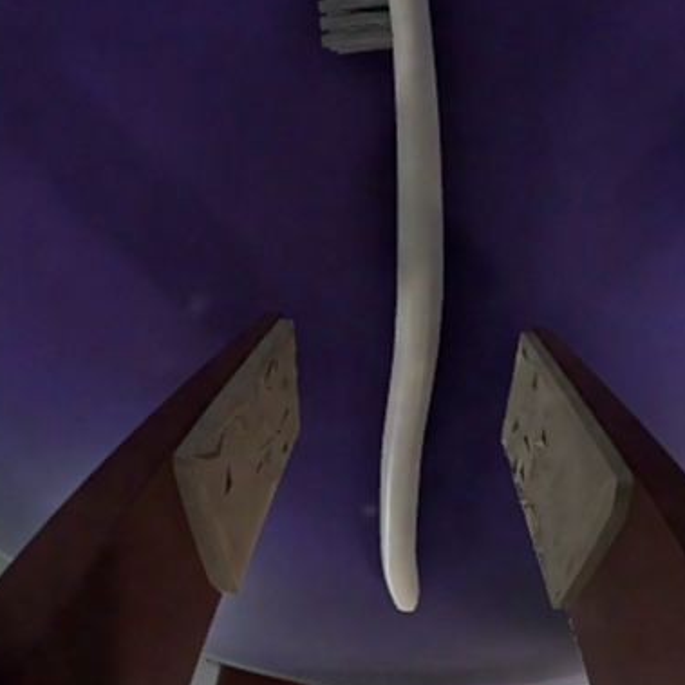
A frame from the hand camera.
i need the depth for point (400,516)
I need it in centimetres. 9.1 centimetres.
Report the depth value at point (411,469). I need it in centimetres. 8.3 centimetres.
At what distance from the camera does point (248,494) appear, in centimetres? 5.0 centimetres.
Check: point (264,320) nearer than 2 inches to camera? No.
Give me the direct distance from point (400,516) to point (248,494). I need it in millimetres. 53 millimetres.
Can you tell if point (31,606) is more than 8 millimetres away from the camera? Yes.
